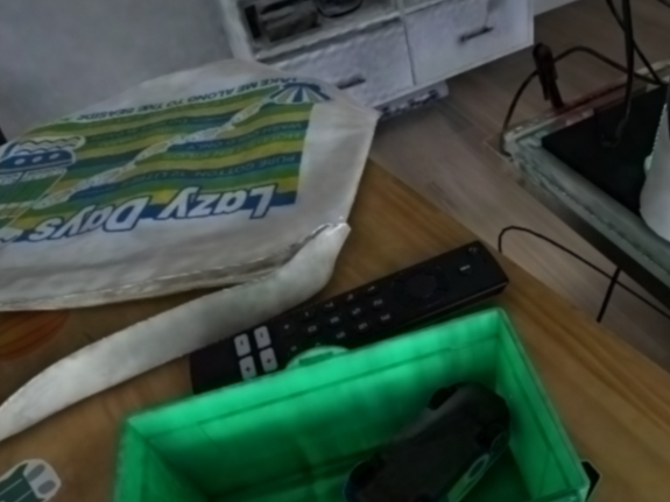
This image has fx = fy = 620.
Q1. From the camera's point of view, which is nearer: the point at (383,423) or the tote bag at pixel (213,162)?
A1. point at (383,423)

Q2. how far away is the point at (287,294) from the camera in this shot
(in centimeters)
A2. 32.5

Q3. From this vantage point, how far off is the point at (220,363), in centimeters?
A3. 29.7

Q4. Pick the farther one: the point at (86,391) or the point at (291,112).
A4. point at (291,112)

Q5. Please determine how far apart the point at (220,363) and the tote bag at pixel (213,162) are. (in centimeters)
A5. 20.3

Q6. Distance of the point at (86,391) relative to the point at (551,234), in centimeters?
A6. 158.4

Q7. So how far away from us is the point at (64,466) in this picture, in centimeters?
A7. 29.1

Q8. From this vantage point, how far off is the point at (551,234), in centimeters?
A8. 171.1

